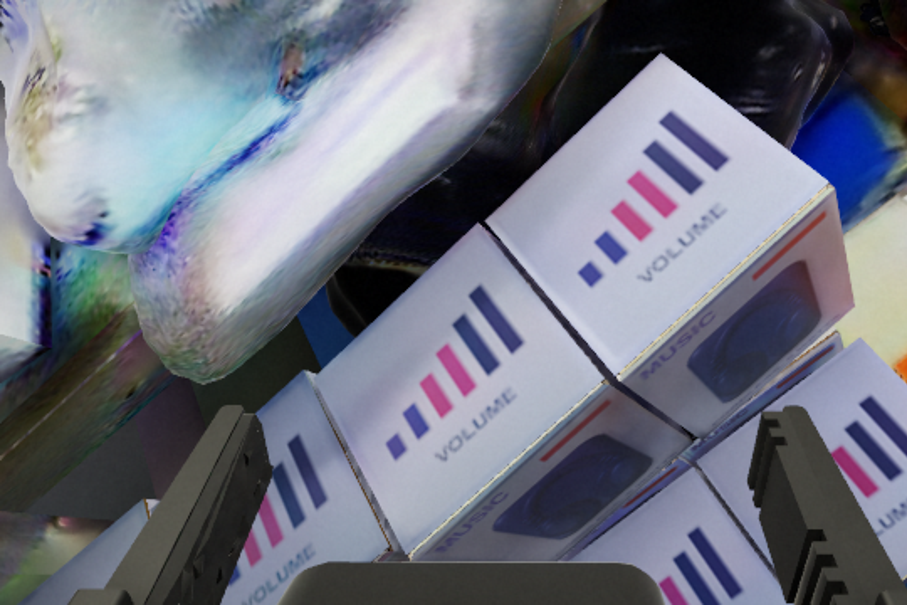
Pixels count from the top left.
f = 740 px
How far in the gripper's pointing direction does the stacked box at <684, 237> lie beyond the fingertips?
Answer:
13.7 cm ahead.
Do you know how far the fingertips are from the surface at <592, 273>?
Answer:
Distance is 15.0 cm.
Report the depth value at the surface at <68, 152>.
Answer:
Estimated at 28.8 cm.
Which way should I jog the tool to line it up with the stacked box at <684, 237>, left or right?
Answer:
I'd say right.
